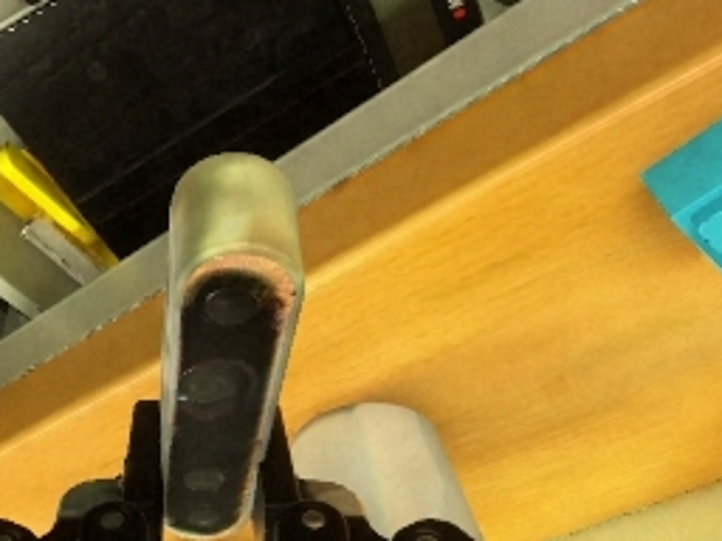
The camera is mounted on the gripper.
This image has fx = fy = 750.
For this image, determine the depth of the spot at (x=164, y=119). (Unit: inches) Roughly is fine. Spell it out. -> thirteen inches
How far is the spot at (x=215, y=164) away from the spot at (x=472, y=128) in inches? Roughly is fine. Spell it out. -> five inches
How far away does the spot at (x=306, y=426) sit from the point where this was shot in inches? Roughly is fine. Spell it out. -> eleven inches
closer one? the spot at (x=551, y=474) / the spot at (x=390, y=367) -> the spot at (x=390, y=367)
